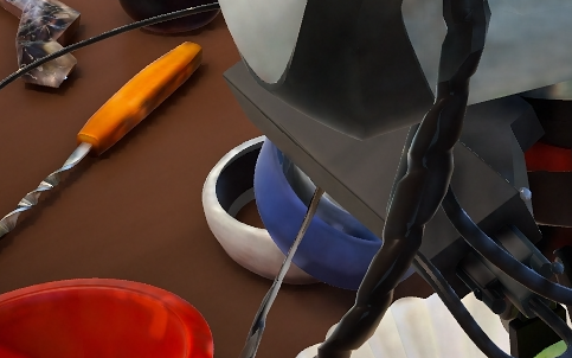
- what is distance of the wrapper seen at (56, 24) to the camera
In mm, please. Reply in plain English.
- Depth: 1449 mm.
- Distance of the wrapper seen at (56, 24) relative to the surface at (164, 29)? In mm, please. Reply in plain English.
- That's roughly 60 mm.
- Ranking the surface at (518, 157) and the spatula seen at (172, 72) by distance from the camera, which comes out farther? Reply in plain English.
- the spatula seen at (172, 72)
